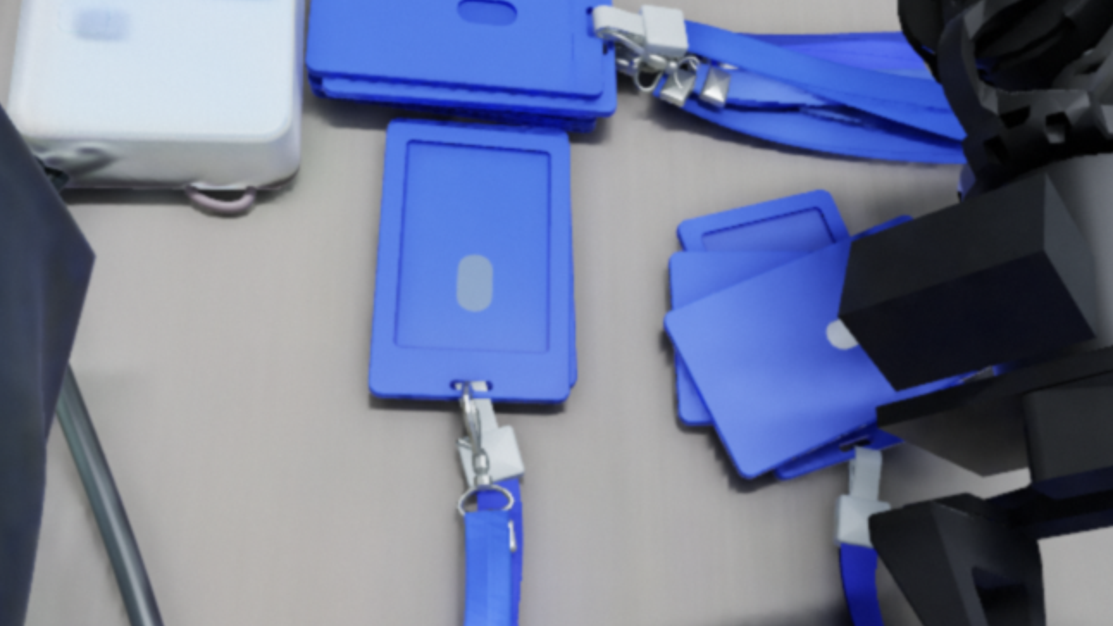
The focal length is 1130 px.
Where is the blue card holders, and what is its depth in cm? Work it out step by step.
Pixel: (467, 245)
Opposite edges: (377, 260), (570, 267)
Apparent size = √((570 - 377)² + (267 - 260)²) = 193 px
True size ≈ 6.9 cm
Depth = focal length × true size / apparent size = 1130 × 6.9 / 193 = 40.4 cm
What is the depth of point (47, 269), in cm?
29.0
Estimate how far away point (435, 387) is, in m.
0.390
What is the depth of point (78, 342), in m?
0.378
